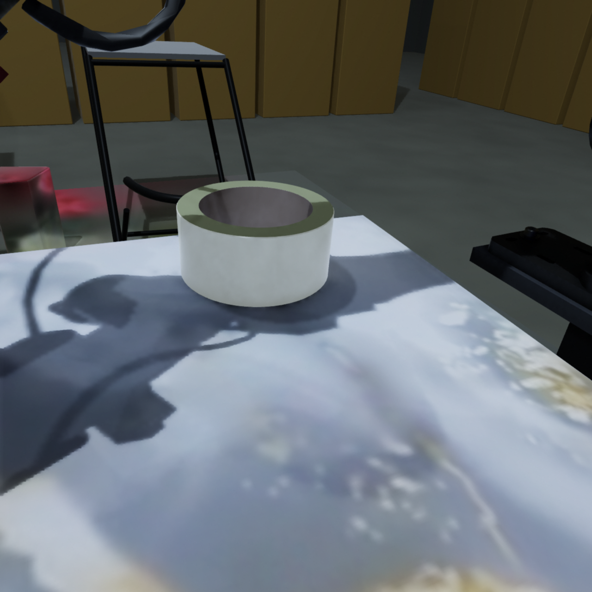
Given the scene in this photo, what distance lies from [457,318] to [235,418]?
0.16 m

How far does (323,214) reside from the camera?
317 millimetres

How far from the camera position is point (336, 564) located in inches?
6.61

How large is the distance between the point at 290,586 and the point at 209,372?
0.11m

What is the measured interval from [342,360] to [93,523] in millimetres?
141

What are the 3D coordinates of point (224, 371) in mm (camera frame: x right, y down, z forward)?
(-37, 39, 252)

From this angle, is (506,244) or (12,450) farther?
(506,244)

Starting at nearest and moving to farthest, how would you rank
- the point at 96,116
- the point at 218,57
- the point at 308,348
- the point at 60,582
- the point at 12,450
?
1. the point at 60,582
2. the point at 12,450
3. the point at 308,348
4. the point at 96,116
5. the point at 218,57

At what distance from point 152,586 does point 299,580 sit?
0.159ft

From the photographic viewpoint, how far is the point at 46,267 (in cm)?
33.5

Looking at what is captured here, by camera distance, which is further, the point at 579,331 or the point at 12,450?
the point at 579,331

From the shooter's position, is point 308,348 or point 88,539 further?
point 308,348

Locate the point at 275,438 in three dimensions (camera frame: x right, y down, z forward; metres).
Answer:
(-0.009, 0.063, 0.215)

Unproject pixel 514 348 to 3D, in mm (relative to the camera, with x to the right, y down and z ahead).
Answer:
(128, 31, 284)

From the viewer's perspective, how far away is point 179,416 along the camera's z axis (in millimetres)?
223

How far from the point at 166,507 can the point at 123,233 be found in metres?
1.70

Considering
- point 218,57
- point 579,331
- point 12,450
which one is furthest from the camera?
point 218,57

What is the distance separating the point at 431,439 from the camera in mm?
220

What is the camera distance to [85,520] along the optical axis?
0.579 feet

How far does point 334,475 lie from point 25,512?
11.7 cm

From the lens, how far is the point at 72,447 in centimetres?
20.4

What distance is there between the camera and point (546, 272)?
336mm

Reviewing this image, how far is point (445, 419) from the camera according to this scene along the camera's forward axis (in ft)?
0.76
